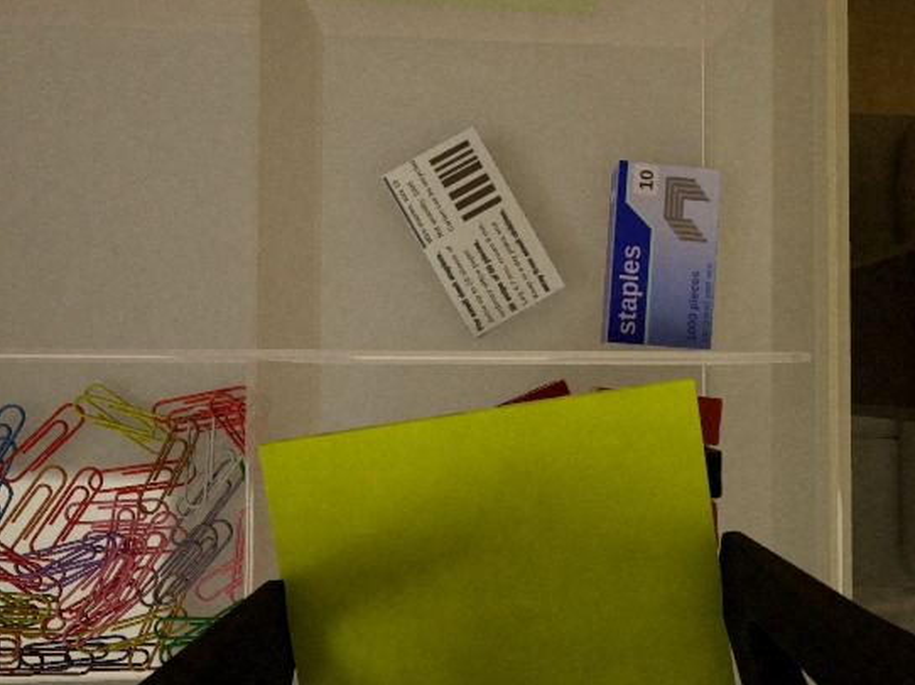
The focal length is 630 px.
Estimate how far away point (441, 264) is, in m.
0.17
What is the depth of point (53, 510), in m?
0.17
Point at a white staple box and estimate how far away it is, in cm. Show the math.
Location: (439, 183)
Edge pixels: (427, 151), (521, 314)
Span in pixels = √((521 - 427)² + (314 - 151)²) = 188 px
True span ≈ 5.1 cm
Depth = focal length × true span / span in pixels = 630 × 5.1 / 188 = 17.1 cm
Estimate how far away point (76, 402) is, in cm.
17.2
